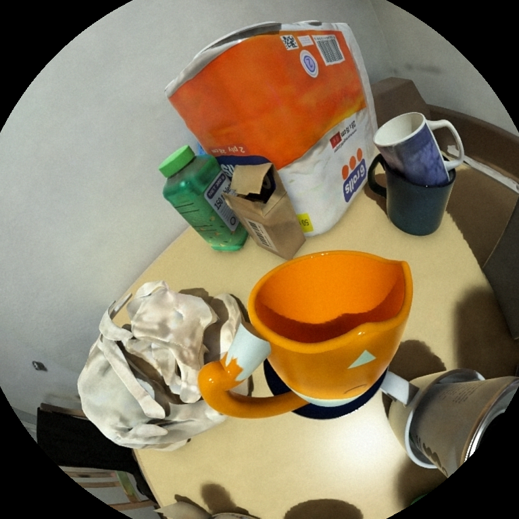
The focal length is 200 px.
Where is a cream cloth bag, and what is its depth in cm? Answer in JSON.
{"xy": [169, 358], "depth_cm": 20.2}
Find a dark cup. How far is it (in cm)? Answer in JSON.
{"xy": [405, 208], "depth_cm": 20.2}
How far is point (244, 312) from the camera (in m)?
0.28
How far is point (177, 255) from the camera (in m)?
0.45
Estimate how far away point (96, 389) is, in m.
0.14
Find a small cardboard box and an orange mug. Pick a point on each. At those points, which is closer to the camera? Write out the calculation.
Small cardboard box: pixel (283, 234), depth ≈ 26.1 cm
Orange mug: pixel (347, 311), depth ≈ 13.8 cm
Compare the depths: 13.8 < 26.1
Closer: orange mug
